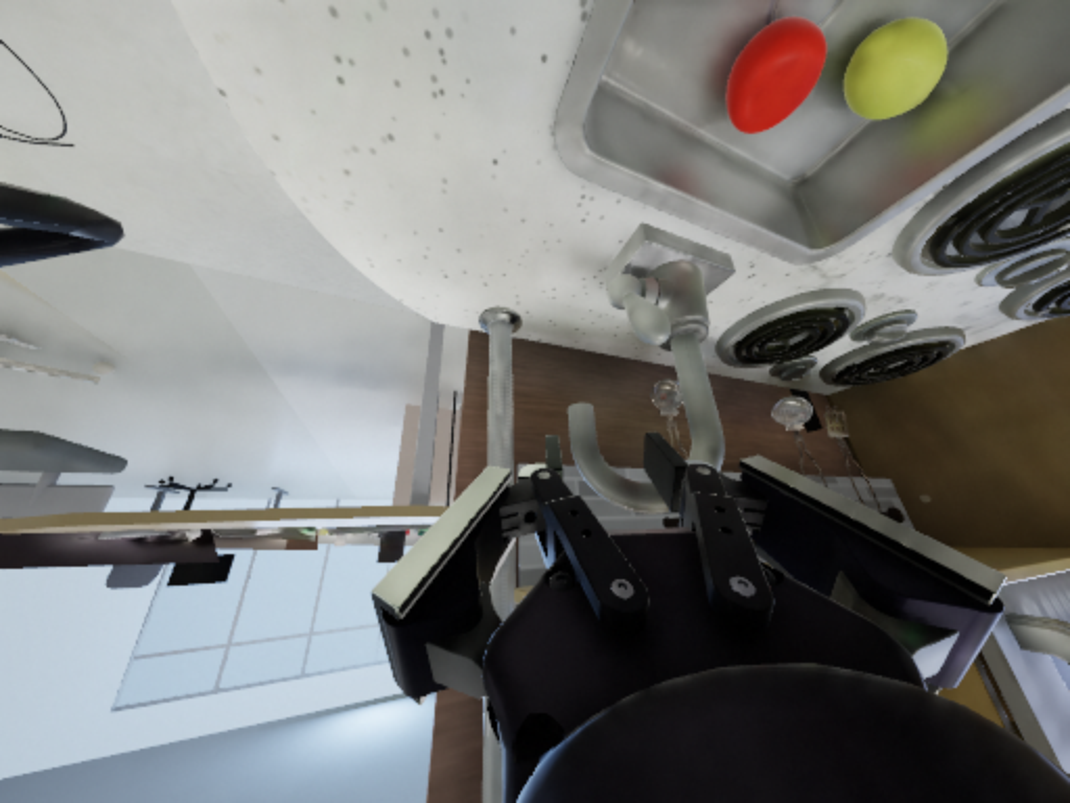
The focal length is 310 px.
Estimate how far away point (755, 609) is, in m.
0.062
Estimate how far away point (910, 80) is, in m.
0.178
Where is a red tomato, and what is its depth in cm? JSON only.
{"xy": [772, 97], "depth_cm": 18.2}
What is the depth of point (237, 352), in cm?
133.9
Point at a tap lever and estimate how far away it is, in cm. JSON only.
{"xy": [646, 323], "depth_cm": 18.8}
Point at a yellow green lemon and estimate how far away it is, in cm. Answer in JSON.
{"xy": [876, 76], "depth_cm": 18.0}
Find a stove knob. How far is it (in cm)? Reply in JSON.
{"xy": [1035, 270], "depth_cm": 26.4}
